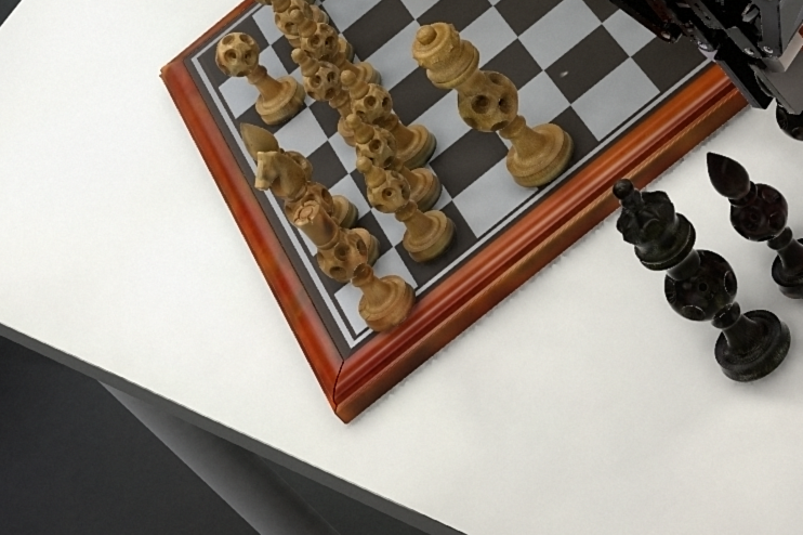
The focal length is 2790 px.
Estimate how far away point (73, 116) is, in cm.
176.2
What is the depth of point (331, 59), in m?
1.532
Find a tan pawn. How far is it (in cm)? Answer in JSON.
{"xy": [419, 235], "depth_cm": 141.4}
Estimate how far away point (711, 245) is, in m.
1.327
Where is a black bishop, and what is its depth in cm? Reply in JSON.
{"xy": [760, 201], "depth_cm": 124.0}
